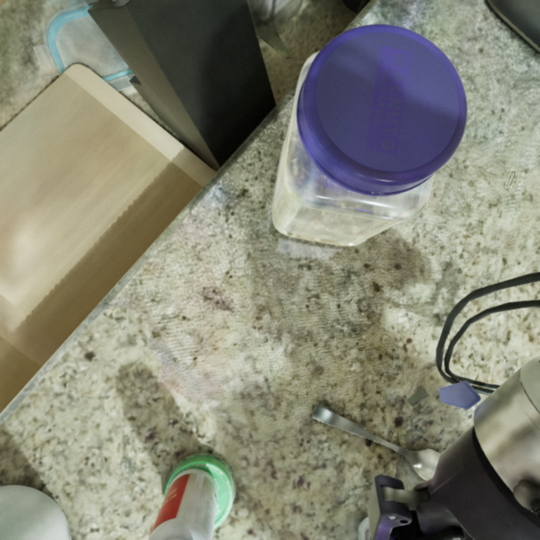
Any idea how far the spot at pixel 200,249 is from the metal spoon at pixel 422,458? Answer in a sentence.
Measured in 3D, the distance from the spot at pixel 200,249 to the metal spoon at pixel 422,458 is 337mm.
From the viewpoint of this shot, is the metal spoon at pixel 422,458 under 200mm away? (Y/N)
N
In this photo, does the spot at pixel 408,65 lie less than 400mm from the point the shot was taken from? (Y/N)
Y
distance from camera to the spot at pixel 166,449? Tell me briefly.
The spot at pixel 166,449 sits 334mm from the camera.
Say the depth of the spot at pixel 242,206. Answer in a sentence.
The camera is separated from the spot at pixel 242,206 by 367mm.
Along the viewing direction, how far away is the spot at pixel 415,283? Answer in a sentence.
The spot at pixel 415,283 lies at roughly 374mm from the camera.
